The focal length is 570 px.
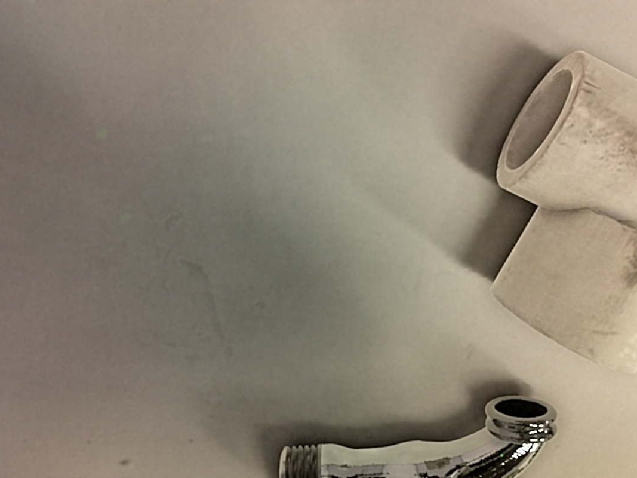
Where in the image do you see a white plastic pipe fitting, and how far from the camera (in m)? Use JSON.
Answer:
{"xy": [613, 252], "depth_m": 0.115}

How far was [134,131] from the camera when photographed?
0.144 meters

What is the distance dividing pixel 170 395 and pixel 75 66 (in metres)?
0.091

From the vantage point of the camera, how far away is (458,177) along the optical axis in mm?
147

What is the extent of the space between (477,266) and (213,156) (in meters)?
0.076

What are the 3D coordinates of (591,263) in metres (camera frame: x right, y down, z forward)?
(0.057, 0.005, 0.117)

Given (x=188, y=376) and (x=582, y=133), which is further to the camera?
(x=188, y=376)

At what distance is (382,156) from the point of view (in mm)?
145

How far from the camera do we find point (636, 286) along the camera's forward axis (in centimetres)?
11.5

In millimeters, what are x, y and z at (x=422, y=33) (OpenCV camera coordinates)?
(26, -50, 138)

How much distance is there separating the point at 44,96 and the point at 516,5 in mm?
118

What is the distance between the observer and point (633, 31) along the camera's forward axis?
0.138m

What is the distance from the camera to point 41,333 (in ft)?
0.517

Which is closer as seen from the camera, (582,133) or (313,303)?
(582,133)

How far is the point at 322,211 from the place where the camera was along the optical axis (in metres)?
0.149

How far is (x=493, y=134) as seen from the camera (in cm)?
14.4

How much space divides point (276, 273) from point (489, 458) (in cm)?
7.4

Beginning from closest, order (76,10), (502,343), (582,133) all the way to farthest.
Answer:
(582,133) < (76,10) < (502,343)
